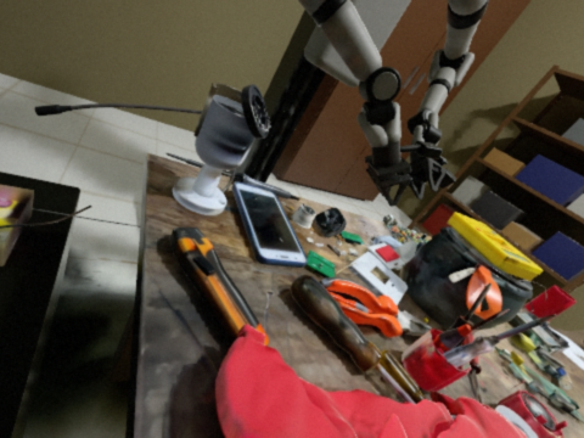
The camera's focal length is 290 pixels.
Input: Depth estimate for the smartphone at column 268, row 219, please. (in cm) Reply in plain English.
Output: Roughly 41.6 cm.
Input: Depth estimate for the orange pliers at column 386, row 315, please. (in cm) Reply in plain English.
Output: Roughly 36.4 cm.
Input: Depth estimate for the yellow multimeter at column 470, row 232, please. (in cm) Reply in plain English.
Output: Roughly 49.3 cm.
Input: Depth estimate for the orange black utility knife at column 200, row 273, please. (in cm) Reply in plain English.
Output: Roughly 26.0 cm.
